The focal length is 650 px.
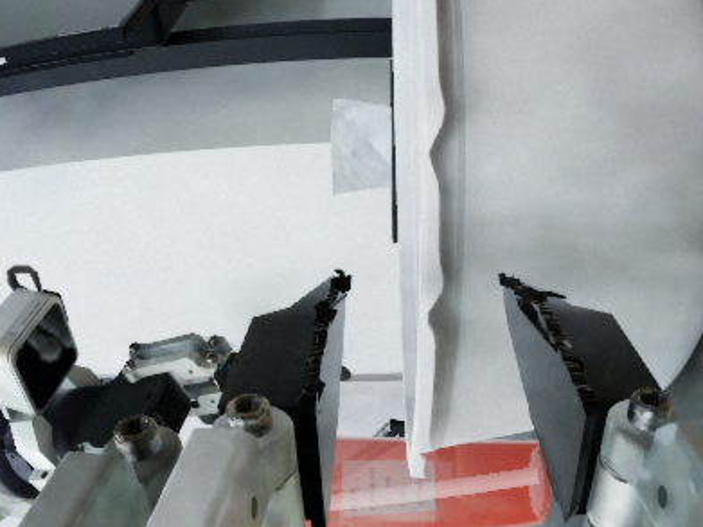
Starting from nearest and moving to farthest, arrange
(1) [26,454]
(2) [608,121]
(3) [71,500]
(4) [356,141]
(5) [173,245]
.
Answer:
1. (3) [71,500]
2. (2) [608,121]
3. (1) [26,454]
4. (4) [356,141]
5. (5) [173,245]

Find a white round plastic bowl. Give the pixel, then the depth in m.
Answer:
(576, 67), 0.144 m

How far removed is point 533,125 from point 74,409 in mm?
246

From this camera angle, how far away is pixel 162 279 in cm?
108.4

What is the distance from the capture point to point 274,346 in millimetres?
93

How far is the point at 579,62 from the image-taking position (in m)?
0.144

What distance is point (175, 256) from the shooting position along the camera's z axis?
3.430 feet

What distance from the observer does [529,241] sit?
14.9 centimetres

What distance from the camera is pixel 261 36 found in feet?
2.969

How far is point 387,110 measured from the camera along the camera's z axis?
2.385 ft

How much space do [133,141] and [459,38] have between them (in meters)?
0.881

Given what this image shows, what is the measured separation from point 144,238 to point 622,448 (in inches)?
40.21

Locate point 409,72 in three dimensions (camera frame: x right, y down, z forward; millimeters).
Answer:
(30, -103, 336)

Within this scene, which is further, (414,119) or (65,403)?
(414,119)

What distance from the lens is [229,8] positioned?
1.305 m

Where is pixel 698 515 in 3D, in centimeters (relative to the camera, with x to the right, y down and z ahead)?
(3.2, 2.3, 5.1)

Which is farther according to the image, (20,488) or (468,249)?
(20,488)

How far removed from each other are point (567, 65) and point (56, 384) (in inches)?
9.75
